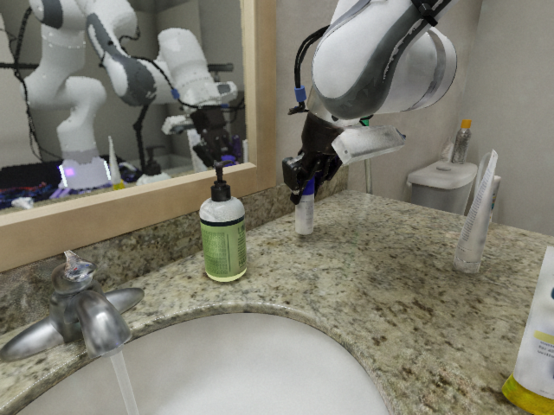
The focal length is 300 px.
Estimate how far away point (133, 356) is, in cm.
43.0
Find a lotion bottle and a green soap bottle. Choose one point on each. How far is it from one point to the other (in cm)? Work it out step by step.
Lotion bottle: pixel (305, 201), depth ≈ 57.7 cm
Green soap bottle: pixel (217, 245), depth ≈ 44.6 cm
Difference in the image plane ≈ 15.5 cm
Depth difference = 57.7 − 44.6 = 13.1 cm
Straight-line distance = √(difference in the image plane² + depth difference²) = √(15.5² + 13.1²) = 20.3 cm
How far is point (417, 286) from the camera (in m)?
0.464
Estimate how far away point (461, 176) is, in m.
1.244
